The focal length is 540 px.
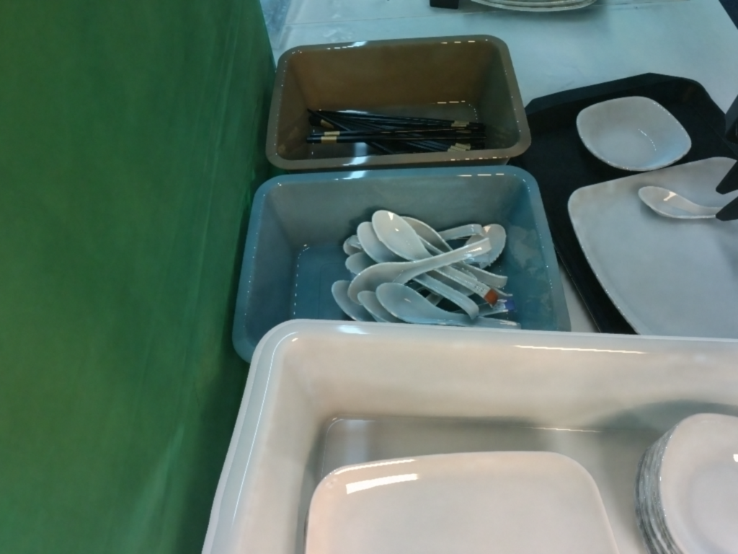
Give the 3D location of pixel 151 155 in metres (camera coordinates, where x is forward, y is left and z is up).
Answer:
(0.369, 0.148, 0.083)

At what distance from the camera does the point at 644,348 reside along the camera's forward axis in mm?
399

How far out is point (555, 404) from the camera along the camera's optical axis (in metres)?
0.475

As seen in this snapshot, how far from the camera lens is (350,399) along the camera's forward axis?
50.3 centimetres

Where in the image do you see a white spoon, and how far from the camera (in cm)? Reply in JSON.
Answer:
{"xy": [667, 200], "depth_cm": 64.4}

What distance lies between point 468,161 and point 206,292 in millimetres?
330

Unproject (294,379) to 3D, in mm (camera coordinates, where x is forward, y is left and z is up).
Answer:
(438, 60, -82)

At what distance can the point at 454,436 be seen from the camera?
1.681 ft

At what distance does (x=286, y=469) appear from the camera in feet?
1.378

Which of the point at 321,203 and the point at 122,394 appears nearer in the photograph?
the point at 122,394

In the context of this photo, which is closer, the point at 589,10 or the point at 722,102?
the point at 722,102

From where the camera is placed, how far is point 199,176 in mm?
460

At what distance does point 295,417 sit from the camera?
1.440 ft

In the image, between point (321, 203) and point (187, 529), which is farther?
point (321, 203)

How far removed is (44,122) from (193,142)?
20.0 centimetres

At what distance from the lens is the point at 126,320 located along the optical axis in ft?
1.062

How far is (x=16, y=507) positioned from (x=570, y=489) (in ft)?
1.249

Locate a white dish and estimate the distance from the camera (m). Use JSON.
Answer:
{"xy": [652, 136], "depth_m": 0.708}

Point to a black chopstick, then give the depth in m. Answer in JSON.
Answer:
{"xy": [335, 139], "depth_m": 0.714}

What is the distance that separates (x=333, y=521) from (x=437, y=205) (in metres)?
0.345
